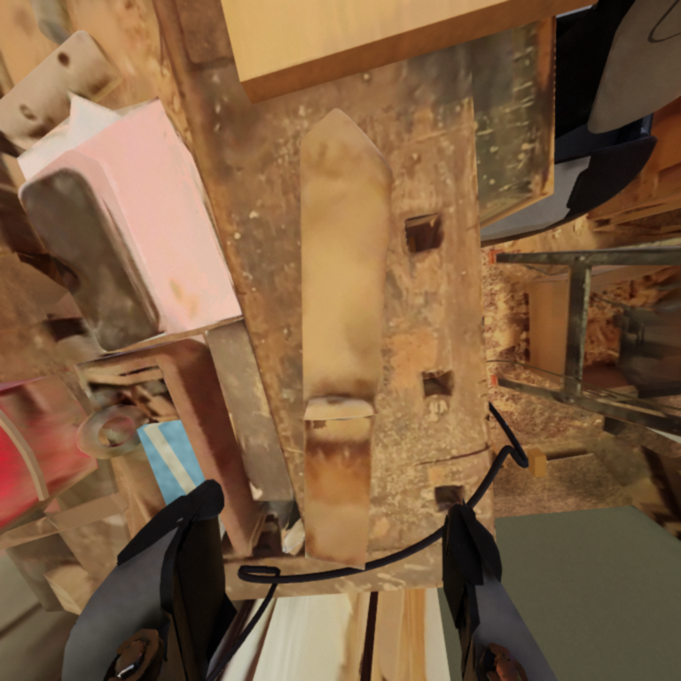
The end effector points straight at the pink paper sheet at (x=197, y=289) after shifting 15 centimetres to the left and 10 centimetres up.
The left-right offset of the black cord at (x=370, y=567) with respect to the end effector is 4 centimetres to the right.
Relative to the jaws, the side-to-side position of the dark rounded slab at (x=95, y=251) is 24 centimetres to the left.
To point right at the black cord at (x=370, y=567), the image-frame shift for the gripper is down.
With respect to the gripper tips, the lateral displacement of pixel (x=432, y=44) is 7 centimetres to the right.
